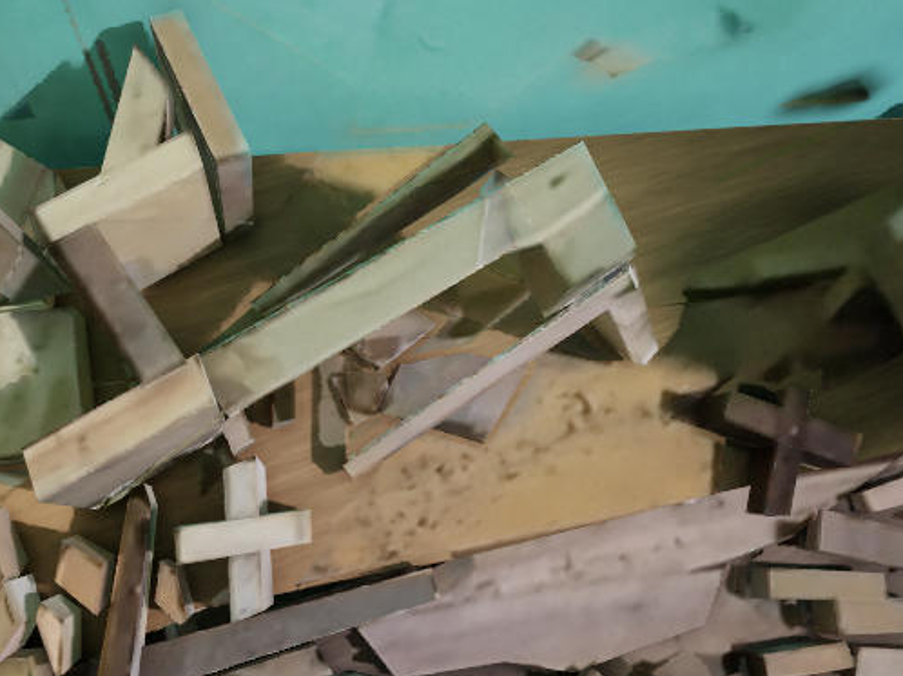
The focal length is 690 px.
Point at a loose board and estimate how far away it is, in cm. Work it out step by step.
Location: (294, 622)
Edge pixels: (137, 672), (432, 577)
Apparent size = √((432 − 137)² + (672 − 577)²) = 310 px
Actual size ≈ 17.6 cm
Depth = focal length × actual size / apparent size = 690 × 17.6 / 310 = 39.2 cm
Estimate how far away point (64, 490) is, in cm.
31.9
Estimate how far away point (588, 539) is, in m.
0.477
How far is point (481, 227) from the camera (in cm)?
33.0
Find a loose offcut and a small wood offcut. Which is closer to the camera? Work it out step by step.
Loose offcut: at (873, 588), depth ≈ 48.8 cm
Small wood offcut: at (178, 595), depth ≈ 37.9 cm
Compare the depths: 37.9 < 48.8
Closer: small wood offcut
